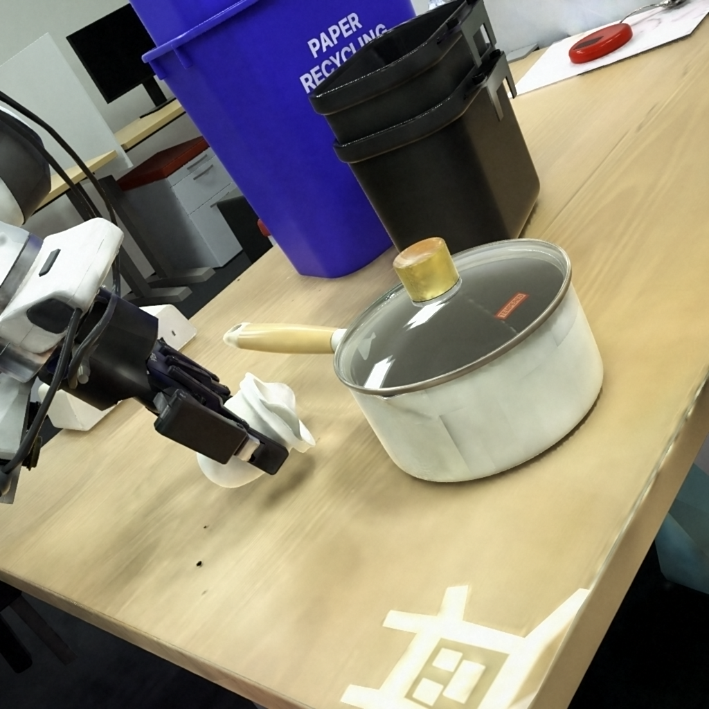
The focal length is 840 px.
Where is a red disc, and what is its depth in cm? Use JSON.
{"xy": [597, 48], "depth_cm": 118.3}
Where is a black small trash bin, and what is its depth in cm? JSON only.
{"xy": [445, 50], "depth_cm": 69.6}
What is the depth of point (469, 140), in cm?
71.9
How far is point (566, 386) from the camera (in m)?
0.511
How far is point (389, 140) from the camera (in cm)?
71.0
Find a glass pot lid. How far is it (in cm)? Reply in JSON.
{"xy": [389, 351], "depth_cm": 52.6}
